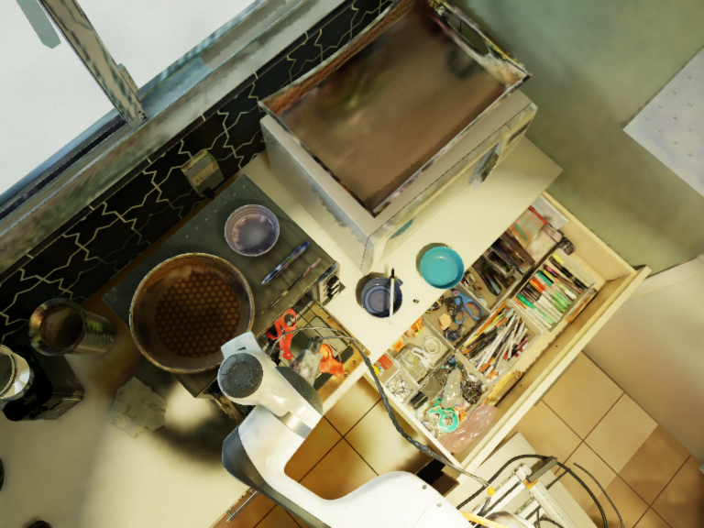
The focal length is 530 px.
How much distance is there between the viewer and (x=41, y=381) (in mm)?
1167

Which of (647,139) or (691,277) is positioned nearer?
(647,139)

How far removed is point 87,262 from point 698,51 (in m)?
1.363

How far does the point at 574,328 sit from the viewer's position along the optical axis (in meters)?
1.546

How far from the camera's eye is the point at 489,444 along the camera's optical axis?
1372 millimetres

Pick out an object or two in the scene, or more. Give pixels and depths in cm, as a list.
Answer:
- metallic container (48,332): 123.8 cm
- pale crumpled scrap (132,400): 131.7 cm
- turquoise bowl (447,273): 143.5 cm
- brown round basket (163,307): 112.4 cm

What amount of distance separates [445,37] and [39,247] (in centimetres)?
102.1

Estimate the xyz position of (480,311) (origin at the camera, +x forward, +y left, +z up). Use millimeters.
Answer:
(1602, -389, -143)

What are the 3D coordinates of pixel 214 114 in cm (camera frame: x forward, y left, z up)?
(120.1, 31.3, 34.0)

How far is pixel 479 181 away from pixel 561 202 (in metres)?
0.400

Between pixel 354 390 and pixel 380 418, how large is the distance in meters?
0.161

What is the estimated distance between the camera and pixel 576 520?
56.14 inches

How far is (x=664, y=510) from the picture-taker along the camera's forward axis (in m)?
2.173

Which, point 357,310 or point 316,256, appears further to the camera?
point 357,310

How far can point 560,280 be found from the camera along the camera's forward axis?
1.608m

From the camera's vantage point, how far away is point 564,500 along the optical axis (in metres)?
1.439

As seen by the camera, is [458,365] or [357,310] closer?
[357,310]

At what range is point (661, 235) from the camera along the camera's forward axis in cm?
141.5
